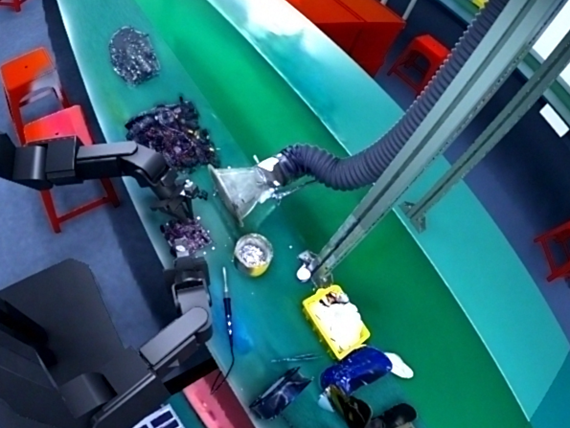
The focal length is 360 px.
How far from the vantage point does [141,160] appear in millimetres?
762

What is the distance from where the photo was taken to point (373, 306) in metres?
0.929

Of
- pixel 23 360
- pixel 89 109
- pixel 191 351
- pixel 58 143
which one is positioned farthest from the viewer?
pixel 89 109

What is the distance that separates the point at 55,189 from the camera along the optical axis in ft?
5.379

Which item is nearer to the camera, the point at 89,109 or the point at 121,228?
the point at 121,228

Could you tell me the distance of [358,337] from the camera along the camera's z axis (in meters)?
0.815

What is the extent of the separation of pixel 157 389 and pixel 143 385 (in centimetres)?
3.5

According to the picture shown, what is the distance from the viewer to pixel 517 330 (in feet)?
3.321

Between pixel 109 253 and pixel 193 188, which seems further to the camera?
pixel 109 253

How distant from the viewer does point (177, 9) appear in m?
1.472

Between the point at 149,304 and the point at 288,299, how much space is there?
2.895 feet

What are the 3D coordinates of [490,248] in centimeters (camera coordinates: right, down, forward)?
(75.7, 11.6, 116.7)

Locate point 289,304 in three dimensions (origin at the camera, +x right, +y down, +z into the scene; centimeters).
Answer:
(1.2, 22.6, 87.1)

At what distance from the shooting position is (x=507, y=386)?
0.898 m

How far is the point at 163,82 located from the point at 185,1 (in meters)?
0.694

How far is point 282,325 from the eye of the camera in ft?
2.753

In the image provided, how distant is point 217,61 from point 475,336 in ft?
4.386
